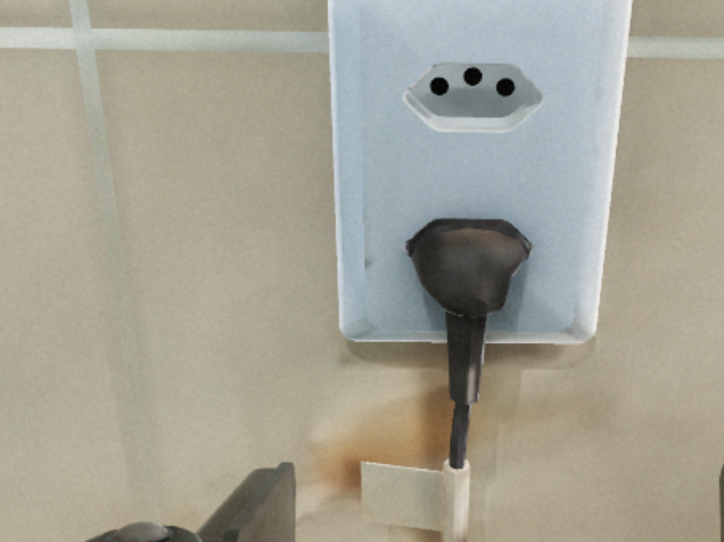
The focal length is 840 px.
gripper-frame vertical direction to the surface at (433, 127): Up.
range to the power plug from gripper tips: 12 centimetres.
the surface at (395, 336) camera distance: 27 centimetres.
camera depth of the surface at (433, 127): 23 centimetres.
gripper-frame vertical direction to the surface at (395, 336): Up.
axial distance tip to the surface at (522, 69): 10 centimetres.
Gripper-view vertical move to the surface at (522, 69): Up.
